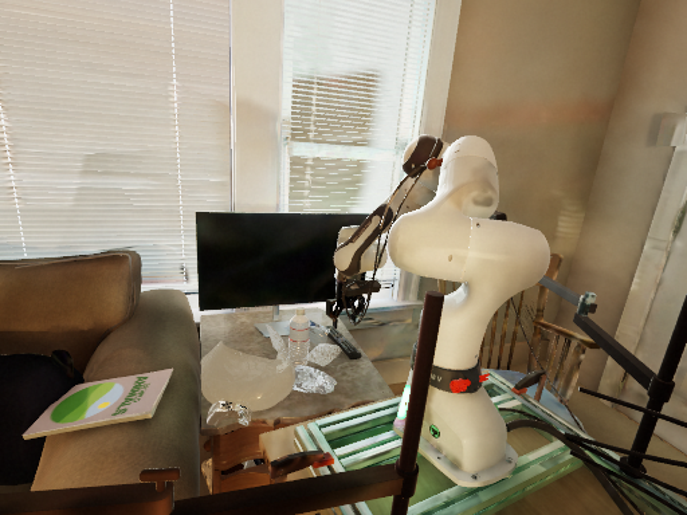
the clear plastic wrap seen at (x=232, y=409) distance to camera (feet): 3.0
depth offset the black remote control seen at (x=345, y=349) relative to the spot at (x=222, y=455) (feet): 1.1
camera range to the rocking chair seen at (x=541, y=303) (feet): 5.0
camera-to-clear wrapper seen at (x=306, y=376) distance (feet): 3.8
